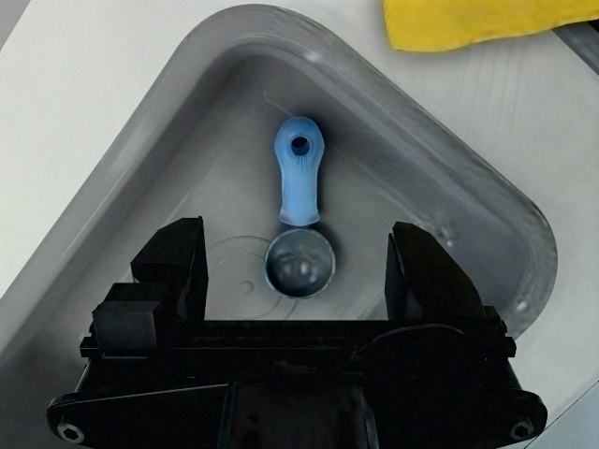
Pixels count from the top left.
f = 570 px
distance point (427, 180) to point (108, 245) (millimeters) ... 161
point (407, 171) observed depth (millimeters) ... 283
lens-to-point (108, 245) distance (millimeters) ... 284
point (383, 245) z-depth (millimeters) ... 303
lens-to-point (426, 243) distance (millimeters) ... 156
depth at point (427, 180) (millimeters) ... 281
depth at point (387, 193) (millimeters) ... 294
